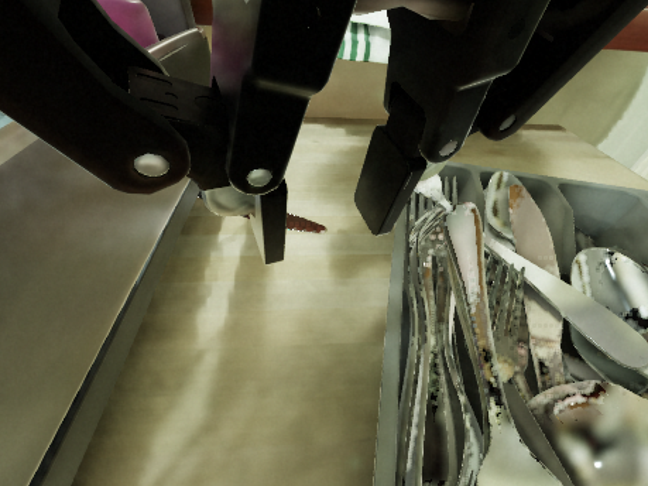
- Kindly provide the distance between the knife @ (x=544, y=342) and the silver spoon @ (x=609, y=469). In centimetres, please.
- 5.3 centimeters
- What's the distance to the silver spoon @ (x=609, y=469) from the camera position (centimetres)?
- 9.6 centimeters
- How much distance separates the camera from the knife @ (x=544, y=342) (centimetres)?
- 13.9 centimeters
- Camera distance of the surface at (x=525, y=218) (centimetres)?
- 19.0 centimeters
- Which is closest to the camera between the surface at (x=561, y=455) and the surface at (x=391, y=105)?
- the surface at (x=391, y=105)
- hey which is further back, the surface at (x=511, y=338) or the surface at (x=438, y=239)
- the surface at (x=438, y=239)
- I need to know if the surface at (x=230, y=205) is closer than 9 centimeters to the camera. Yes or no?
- yes
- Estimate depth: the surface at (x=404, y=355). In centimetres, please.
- 15.9 centimeters
